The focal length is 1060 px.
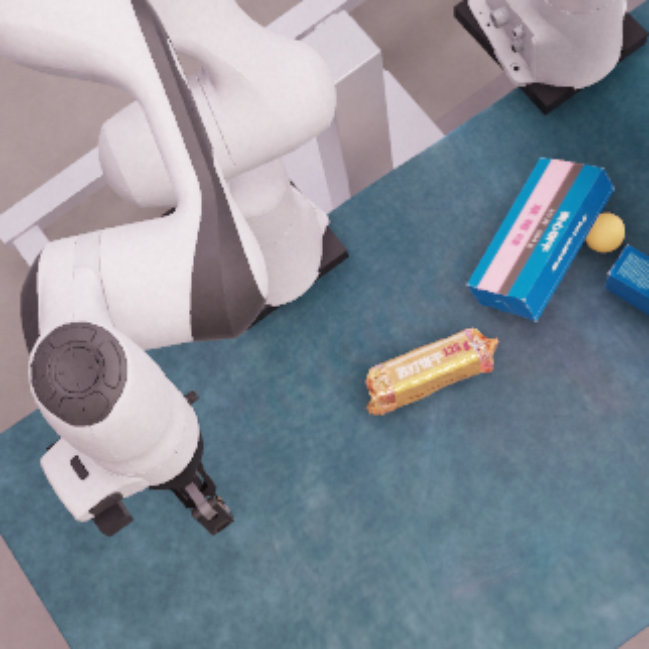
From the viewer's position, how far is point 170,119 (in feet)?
2.576

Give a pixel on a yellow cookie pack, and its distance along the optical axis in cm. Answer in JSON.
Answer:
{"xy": [430, 367], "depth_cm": 132.5}

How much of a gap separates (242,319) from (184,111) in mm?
155

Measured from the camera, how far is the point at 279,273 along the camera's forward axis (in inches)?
53.40

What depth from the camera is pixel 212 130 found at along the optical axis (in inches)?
42.42

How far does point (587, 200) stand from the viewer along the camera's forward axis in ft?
4.437

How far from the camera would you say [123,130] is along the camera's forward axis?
1.083 m

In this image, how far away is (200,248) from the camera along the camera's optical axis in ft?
2.525

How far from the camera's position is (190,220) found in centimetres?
78.1

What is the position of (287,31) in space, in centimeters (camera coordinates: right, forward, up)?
(-7.7, 222.9, 59.1)

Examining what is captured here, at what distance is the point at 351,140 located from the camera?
167.1 cm

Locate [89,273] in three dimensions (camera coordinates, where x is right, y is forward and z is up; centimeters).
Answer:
(-17.1, 77.2, 3.7)
